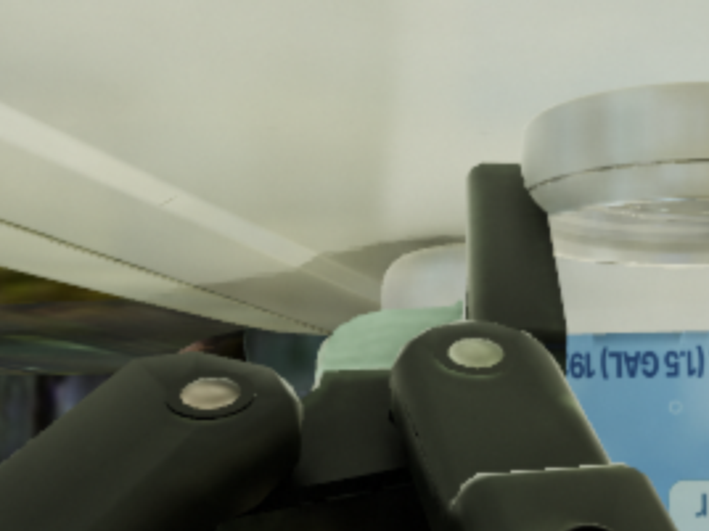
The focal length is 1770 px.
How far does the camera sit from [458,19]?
0.248 meters

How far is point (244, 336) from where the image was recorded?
1015mm

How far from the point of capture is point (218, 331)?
1363mm

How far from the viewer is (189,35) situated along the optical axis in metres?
0.260

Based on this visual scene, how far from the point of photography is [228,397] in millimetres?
119

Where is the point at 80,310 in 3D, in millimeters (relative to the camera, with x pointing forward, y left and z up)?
(1227, 185, -30)

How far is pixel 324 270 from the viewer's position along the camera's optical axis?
491 mm

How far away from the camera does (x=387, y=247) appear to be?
1.505 feet

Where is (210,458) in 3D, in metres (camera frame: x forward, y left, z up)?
(0.113, 0.009, -0.012)

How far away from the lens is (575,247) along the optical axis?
172mm

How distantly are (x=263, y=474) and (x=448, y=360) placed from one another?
0.052 ft
